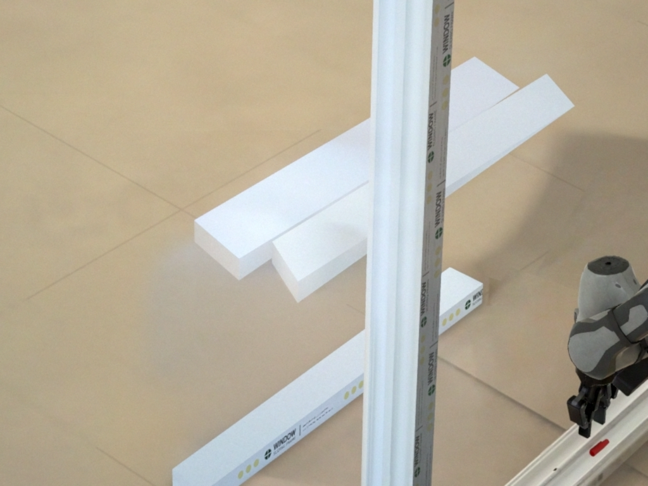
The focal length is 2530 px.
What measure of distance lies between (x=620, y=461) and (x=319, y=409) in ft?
1.722

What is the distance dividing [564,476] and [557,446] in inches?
2.48

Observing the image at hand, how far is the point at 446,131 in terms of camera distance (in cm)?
338.4

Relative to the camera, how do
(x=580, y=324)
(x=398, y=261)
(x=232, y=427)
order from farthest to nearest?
(x=232, y=427)
(x=580, y=324)
(x=398, y=261)

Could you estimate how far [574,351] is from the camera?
159.58 inches

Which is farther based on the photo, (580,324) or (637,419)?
(637,419)

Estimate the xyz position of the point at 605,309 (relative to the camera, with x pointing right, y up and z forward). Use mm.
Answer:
(457, -108, 4099)

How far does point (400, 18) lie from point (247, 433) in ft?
4.023

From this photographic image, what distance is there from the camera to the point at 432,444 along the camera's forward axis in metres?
3.714

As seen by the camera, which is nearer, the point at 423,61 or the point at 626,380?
the point at 423,61

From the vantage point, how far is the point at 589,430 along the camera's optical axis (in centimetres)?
430.0

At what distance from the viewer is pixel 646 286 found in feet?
12.881

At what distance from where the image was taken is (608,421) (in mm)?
4338

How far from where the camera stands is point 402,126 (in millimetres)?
3370

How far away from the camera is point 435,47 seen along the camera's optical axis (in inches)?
128.94

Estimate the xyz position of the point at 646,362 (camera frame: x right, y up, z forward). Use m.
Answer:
(0.534, -0.198, 4.192)

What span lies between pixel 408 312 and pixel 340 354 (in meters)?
0.960

